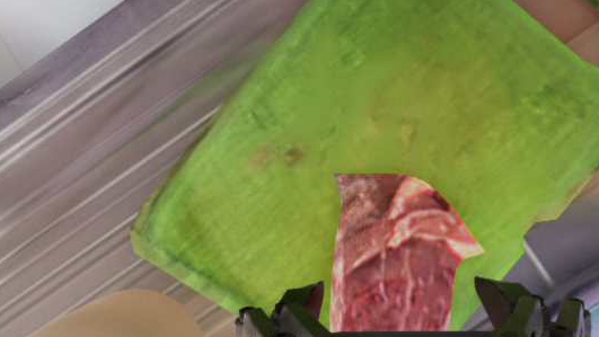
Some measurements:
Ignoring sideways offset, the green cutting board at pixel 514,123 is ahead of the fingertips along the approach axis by 9 millimetres.
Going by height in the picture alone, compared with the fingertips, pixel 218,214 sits higher.
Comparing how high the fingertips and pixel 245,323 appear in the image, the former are higher.
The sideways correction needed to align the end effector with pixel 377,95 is 11 millimetres left.
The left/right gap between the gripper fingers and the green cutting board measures 70 millimetres right.
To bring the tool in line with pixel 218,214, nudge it left.
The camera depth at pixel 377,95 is 235 millimetres.
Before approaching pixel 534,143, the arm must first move 82 millimetres right and 78 millimetres up.
